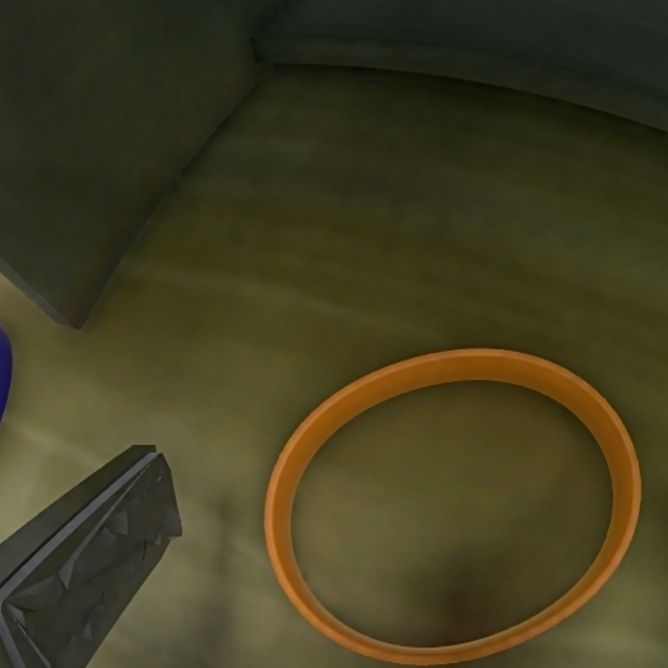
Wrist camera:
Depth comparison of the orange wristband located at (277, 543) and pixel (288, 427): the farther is pixel (288, 427).
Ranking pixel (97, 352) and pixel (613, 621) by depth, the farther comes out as pixel (97, 352).
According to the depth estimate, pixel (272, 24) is 17 cm from the camera.
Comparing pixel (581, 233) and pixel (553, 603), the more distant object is pixel (581, 233).
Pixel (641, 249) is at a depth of 11 cm.
